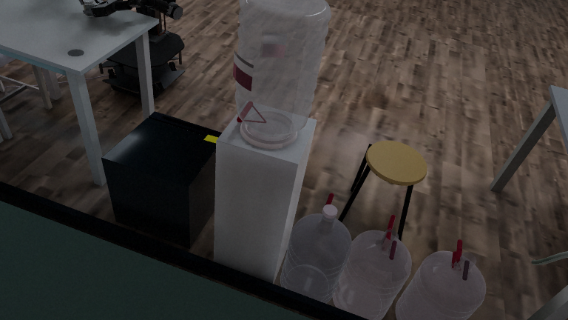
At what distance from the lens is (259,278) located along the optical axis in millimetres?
1932

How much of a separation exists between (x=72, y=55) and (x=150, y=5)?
1.551 feet

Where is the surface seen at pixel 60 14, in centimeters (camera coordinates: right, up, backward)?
(-112.8, 73.3, -209.6)

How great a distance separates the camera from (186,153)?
1.88 m

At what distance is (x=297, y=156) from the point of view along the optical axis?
1438mm

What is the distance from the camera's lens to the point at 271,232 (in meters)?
1.69

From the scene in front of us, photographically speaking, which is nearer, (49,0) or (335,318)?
(335,318)

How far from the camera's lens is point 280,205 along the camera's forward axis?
1.57 meters

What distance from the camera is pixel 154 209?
1.92m

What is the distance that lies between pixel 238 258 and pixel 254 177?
1.768ft

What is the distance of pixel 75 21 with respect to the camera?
206.7 cm

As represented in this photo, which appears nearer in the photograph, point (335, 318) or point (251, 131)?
point (251, 131)

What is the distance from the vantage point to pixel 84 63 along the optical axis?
181.2 centimetres

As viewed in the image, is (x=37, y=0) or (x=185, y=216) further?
(x=37, y=0)

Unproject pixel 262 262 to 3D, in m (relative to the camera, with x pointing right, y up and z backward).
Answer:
(-0.094, -0.454, -1.844)

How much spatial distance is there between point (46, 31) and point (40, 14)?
18.5 cm

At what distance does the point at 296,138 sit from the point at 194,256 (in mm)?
846
